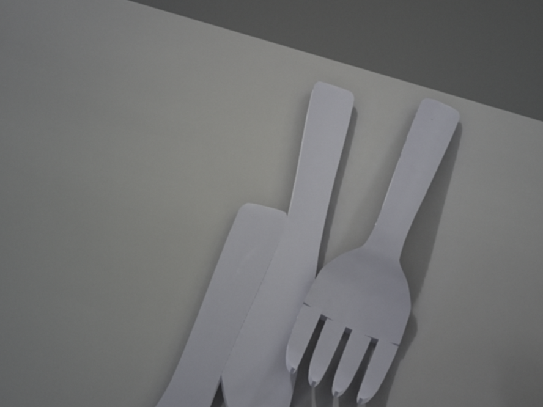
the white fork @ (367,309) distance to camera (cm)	33.0
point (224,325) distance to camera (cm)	31.1
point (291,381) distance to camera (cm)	30.2
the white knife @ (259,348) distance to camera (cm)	30.8
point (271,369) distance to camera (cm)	30.4
